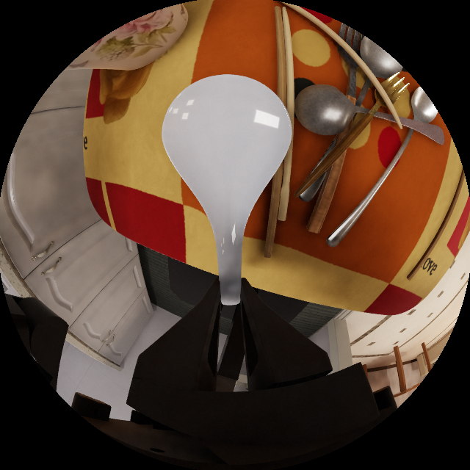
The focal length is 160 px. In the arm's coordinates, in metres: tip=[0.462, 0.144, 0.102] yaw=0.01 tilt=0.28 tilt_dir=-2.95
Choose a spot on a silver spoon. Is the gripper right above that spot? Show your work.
Silver spoon: at (313, 106)
Going straight down, the gripper lands at: (246, 240)
Offset right in the image ≈ 0.043 m
Offset up in the image ≈ 0.121 m
Image right, in the arm's axes = (cos(yaw), sin(yaw)) = (cos(0.01), sin(0.01)) = (1.000, 0.010)
Image up, in the arm's axes = (-sin(yaw), cos(yaw)) = (-0.010, 1.000)
Move = offset right · image right + offset up · image up = 0.043 · (1.000, 0.010) + 0.121 · (-0.010, 1.000) = (0.042, 0.121) m
New position = tip + move = (0.462, 0.144) + (0.042, 0.121) = (0.504, 0.265) m
Distance to move = √(0.042² + 0.121²) = 0.128 m
Lined up (within 0.02 m)? 0.128 ≥ 0.02, so no
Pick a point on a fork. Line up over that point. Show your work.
Fork: at (326, 191)
Going straight down, the gripper lands at: (246, 240)
Offset right in the image ≈ 0.060 m
Offset up in the image ≈ 0.059 m
Image right, in the arm's axes = (cos(yaw), sin(yaw)) = (cos(0.01), sin(0.01)) = (1.000, 0.010)
Image up, in the arm's axes = (-sin(yaw), cos(yaw)) = (-0.010, 1.000)
Move = offset right · image right + offset up · image up = 0.060 · (1.000, 0.010) + 0.059 · (-0.010, 1.000) = (0.059, 0.060) m
New position = tip + move = (0.462, 0.144) + (0.059, 0.060) = (0.521, 0.204) m
Distance to move = √(0.059² + 0.060²) = 0.084 m
Already lined up (within 0.02 m)? 0.084 ≥ 0.02, so no
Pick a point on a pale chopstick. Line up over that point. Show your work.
Pale chopstick: at (290, 81)
Going straight down, the gripper lands at: (246, 240)
Offset right in the image ≈ 0.026 m
Offset up in the image ≈ 0.141 m
Image right, in the arm's axes = (cos(yaw), sin(yaw)) = (cos(0.01), sin(0.01)) = (1.000, 0.010)
Image up, in the arm's axes = (-sin(yaw), cos(yaw)) = (-0.010, 1.000)
Move = offset right · image right + offset up · image up = 0.026 · (1.000, 0.010) + 0.141 · (-0.010, 1.000) = (0.025, 0.141) m
New position = tip + move = (0.462, 0.144) + (0.025, 0.141) = (0.487, 0.285) m
Distance to move = √(0.025² + 0.141²) = 0.143 m
Already lined up (within 0.02 m)? 0.143 ≥ 0.02, so no
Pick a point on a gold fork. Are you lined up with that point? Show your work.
Gold fork: at (313, 176)
Going straight down, the gripper lands at: (246, 240)
Offset right in the image ≈ 0.046 m
Offset up in the image ≈ 0.070 m
Image right, in the arm's axes = (cos(yaw), sin(yaw)) = (cos(0.01), sin(0.01)) = (1.000, 0.010)
Image up, in the arm's axes = (-sin(yaw), cos(yaw)) = (-0.010, 1.000)
Move = offset right · image right + offset up · image up = 0.046 · (1.000, 0.010) + 0.070 · (-0.010, 1.000) = (0.045, 0.070) m
New position = tip + move = (0.462, 0.144) + (0.045, 0.070) = (0.507, 0.214) m
Distance to move = √(0.045² + 0.070²) = 0.083 m
Lined up (within 0.02 m)? 0.083 ≥ 0.02, so no
